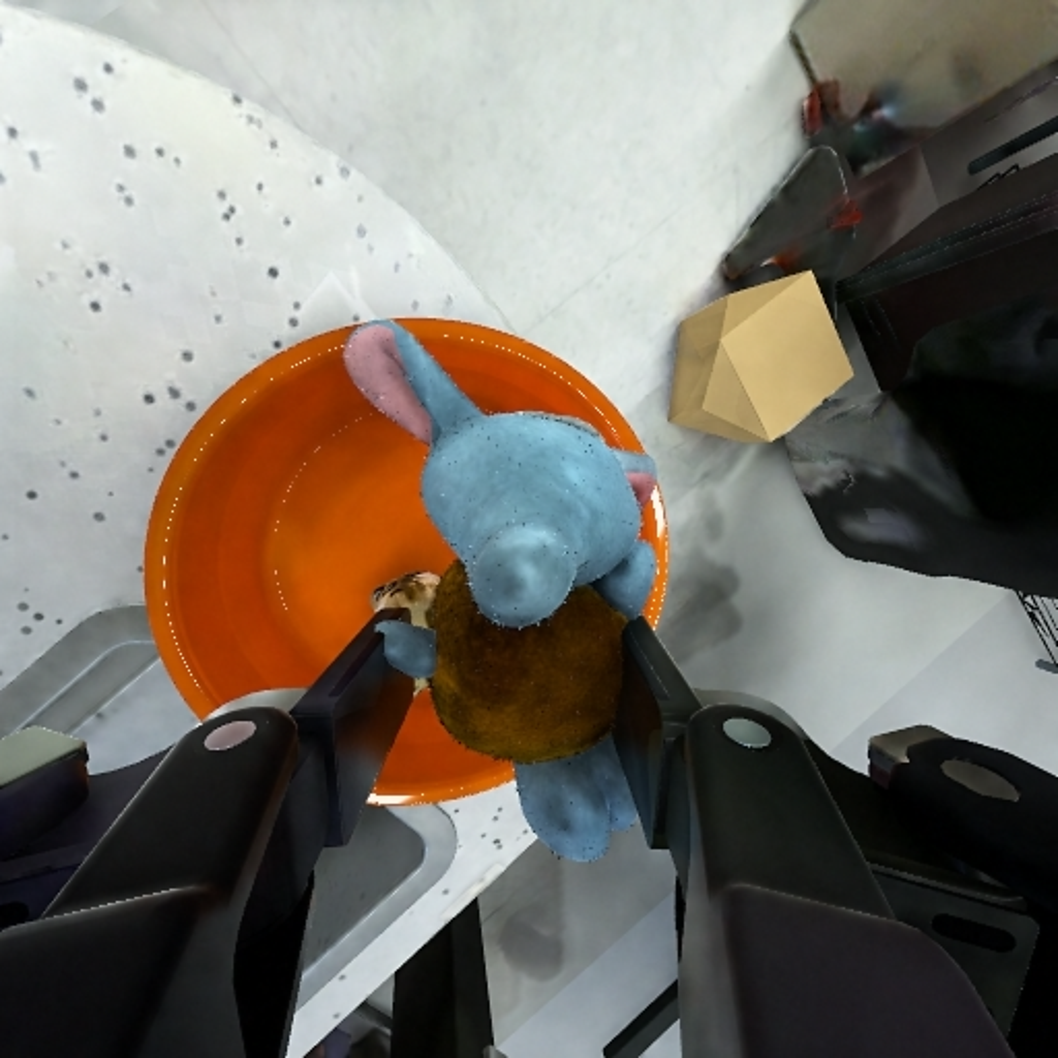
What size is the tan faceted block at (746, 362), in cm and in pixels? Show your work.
True size ~ 23.1 cm
Endpoints: (721, 299), (777, 438)
Apparent size = sqrt((777 - 721)**2 + (438 - 299)**2) = 150 px
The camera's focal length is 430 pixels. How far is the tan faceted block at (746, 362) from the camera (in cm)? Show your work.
Depth = focal length * true size / apparent size = 430 * 23.1 / 150 = 66.2 cm
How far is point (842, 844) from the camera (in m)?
0.033
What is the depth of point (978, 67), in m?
0.595
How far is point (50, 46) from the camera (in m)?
0.125
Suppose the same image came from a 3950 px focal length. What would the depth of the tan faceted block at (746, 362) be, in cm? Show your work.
Depth = focal length * true size / apparent size = 3950 * 23.1 / 150 = 608.3 cm
